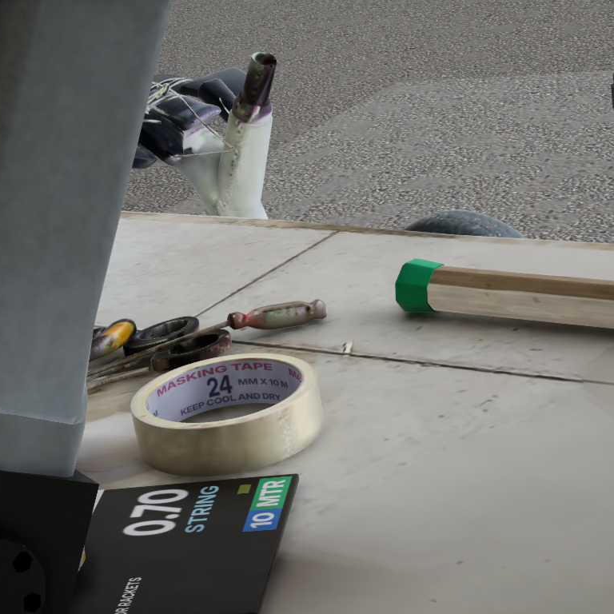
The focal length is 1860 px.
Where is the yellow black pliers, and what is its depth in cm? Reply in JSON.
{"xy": [123, 331], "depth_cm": 103.4}
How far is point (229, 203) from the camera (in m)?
1.55
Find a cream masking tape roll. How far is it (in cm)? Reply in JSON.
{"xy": [180, 452], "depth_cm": 87.0}
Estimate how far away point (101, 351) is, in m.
1.02
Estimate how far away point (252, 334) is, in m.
1.04
